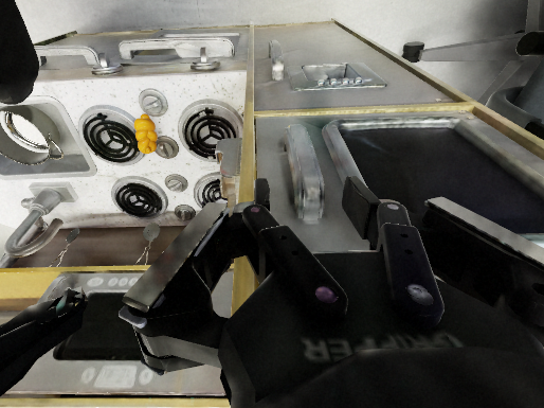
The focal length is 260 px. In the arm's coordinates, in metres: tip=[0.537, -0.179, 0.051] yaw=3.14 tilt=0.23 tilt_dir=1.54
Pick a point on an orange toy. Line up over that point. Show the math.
Orange toy: at (142, 135)
Spot straight below the gripper: (303, 182)
Offset right in the picture ≈ -0.250 m
Offset up in the picture ≈ -0.125 m (measured in the arm's xy plane; from this camera angle, the point appears above the landing spot)
Picture right, in the arm's axes = (cos(yaw), sin(yaw)) = (cos(3.14), sin(3.14)) = (-1.000, 0.002)
Picture up, in the arm's axes = (-sin(yaw), cos(yaw)) = (-0.002, -1.000)
Move = offset right · picture right + offset up · picture up = -0.250 · (-1.000, 0.002) + (-0.125) · (-0.002, -1.000) = (0.250, 0.124) m
Target = tip + move = (0.537, -0.179) + (0.250, 0.124) = (0.787, -0.055) m
Distance to move = √(0.250² + 0.124²) = 0.279 m
Lined up before the move (within 0.02 m)? 0.279 ≥ 0.02, so no
